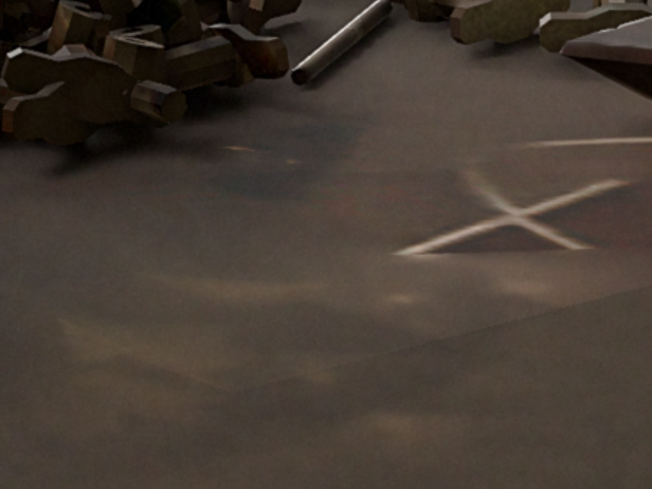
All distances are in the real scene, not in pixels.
Q1. Report the point-to-point distance between the point at (15, 138) and the point at (179, 48). Write numbers in words.
A1. Sixty-six millimetres

Q2. Distance of the point at (36, 92) relative to the point at (334, 53)? Write numbers in words.
A2. One hundred eight millimetres

Q3. Tell me the distance between the point at (36, 131) and the point at (500, 23). Write numbers in words.
A3. One hundred fifty-seven millimetres

Q4. I want to know how far the point at (15, 138) is from the camera. Write numbers in words.
A4. One thousand eighty-nine millimetres

Q5. Depth to the point at (500, 23), please. Write numbers in words.
A5. One thousand one hundred ninety-six millimetres

